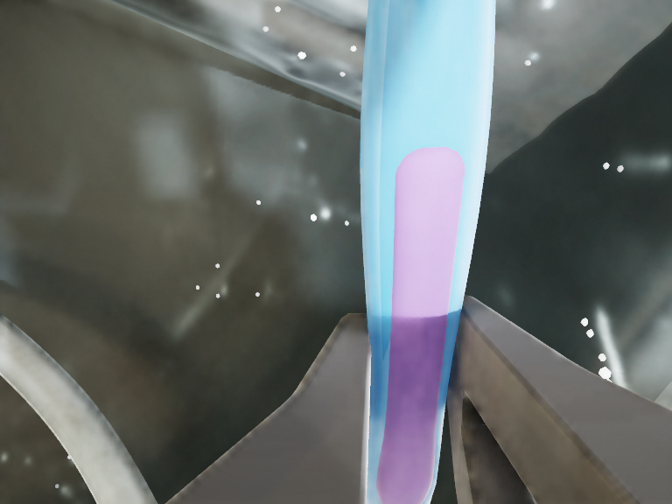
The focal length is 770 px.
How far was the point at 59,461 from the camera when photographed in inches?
13.03

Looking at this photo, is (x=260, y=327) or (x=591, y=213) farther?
(x=260, y=327)

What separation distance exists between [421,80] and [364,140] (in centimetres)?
1.0

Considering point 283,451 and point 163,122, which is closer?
point 283,451

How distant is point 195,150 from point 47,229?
0.078 meters

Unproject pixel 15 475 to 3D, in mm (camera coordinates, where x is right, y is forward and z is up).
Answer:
(-138, 331, -97)

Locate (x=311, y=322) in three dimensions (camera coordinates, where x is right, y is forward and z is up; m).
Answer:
(-0.009, 0.298, -0.027)

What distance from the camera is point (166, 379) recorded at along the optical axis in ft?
1.074

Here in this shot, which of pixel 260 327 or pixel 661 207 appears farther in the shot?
pixel 260 327

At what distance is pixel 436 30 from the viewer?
72 millimetres

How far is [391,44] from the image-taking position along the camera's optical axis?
0.240 ft

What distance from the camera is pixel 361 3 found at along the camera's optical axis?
8.24 inches

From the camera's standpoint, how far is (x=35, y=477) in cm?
33.0

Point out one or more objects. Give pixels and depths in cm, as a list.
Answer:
- grey hose (112, 467): 25.3 cm

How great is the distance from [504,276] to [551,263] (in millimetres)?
20

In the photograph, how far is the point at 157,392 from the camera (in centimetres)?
32.8

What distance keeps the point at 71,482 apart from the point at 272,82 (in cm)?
18.8

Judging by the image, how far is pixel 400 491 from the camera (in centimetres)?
12.0
